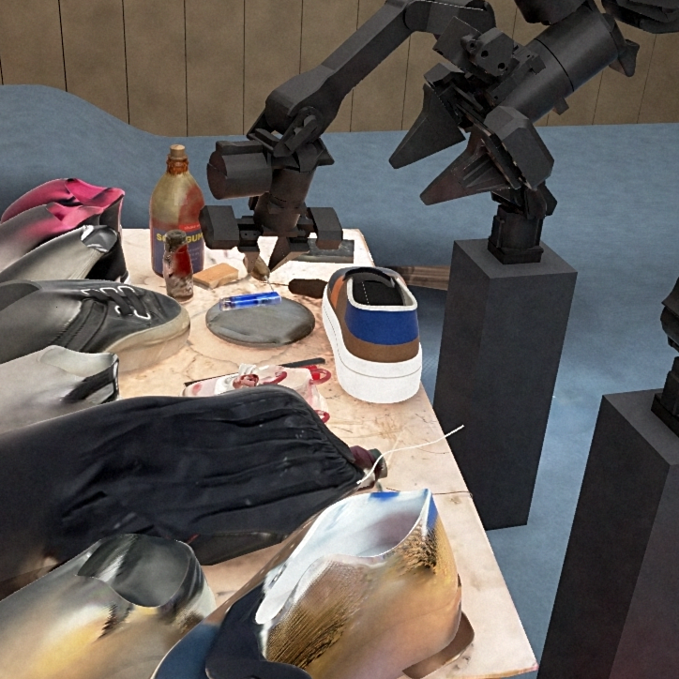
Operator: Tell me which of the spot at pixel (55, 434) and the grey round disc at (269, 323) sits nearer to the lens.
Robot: the spot at pixel (55, 434)
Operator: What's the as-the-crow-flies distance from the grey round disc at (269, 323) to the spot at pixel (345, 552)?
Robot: 484 mm
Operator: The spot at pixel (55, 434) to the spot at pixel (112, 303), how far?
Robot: 272 mm
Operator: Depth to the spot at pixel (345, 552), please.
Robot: 756 mm
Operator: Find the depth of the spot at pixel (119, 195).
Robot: 1335 mm
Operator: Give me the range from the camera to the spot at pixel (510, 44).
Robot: 761 mm
